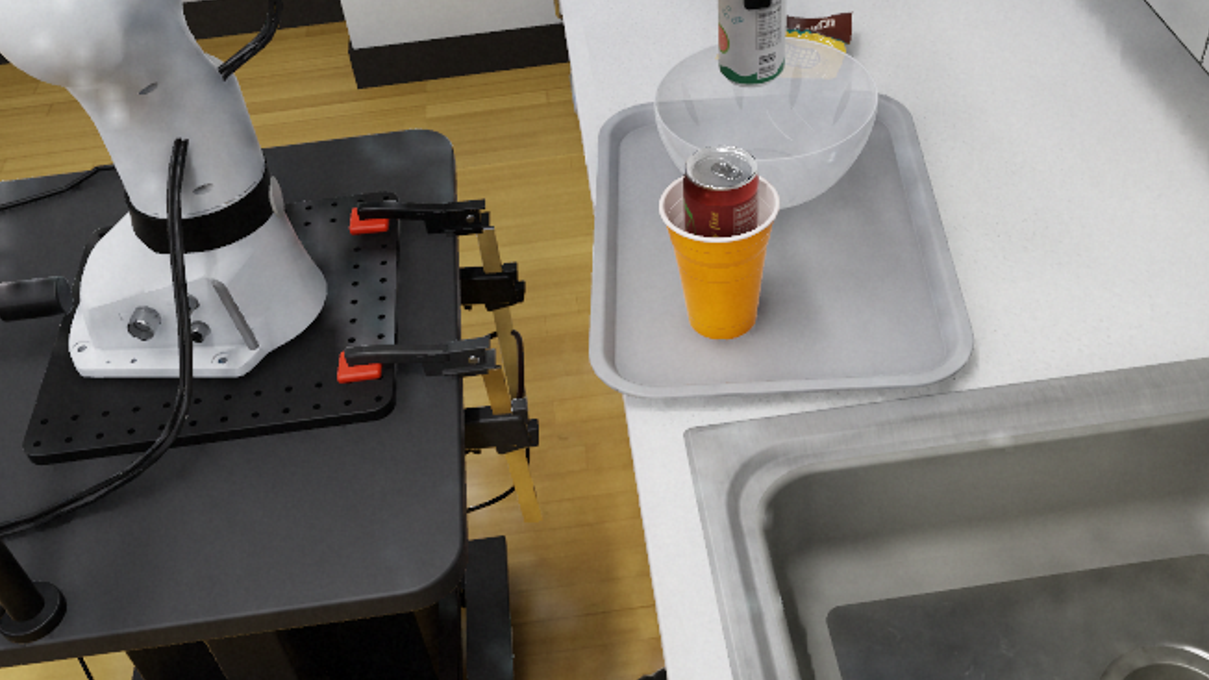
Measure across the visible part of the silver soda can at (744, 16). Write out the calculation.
Actual size ≈ 5.7 cm
Endpoints: (718, 16), (786, 16)
Apparent size = 786 - 718 = 68 px
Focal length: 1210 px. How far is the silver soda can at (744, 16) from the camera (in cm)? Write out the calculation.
Distance from the camera = focal length × actual size / apparent size = 1210 × 5.7 / 68 = 101.4 cm
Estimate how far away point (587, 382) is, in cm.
216.7
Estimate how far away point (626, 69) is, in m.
1.29
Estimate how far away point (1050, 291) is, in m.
1.00
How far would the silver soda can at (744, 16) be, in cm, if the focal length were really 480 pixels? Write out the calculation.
Distance from the camera = focal length × actual size / apparent size = 480 × 5.7 / 68 = 40.2 cm
